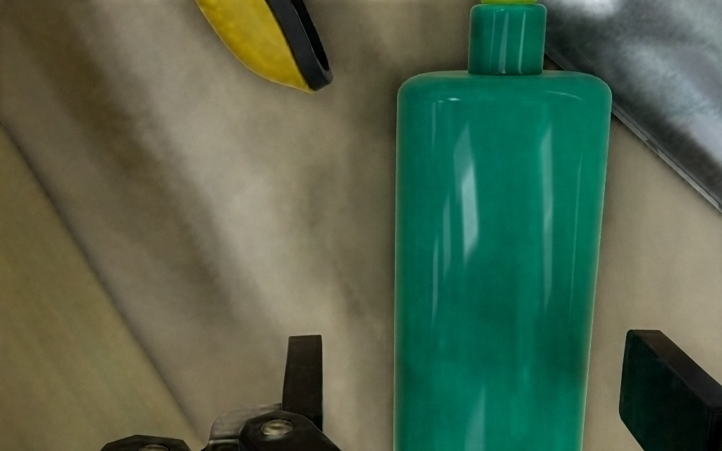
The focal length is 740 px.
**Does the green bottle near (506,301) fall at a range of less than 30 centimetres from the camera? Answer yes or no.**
Yes.

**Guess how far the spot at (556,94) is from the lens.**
15 centimetres.

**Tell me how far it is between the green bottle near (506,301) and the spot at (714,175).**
7 centimetres.

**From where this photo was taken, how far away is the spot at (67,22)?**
17 centimetres.

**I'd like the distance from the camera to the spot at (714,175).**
18 centimetres.

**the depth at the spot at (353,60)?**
18 centimetres.

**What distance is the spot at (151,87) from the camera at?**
18 centimetres.

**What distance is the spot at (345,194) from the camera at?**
19 centimetres.

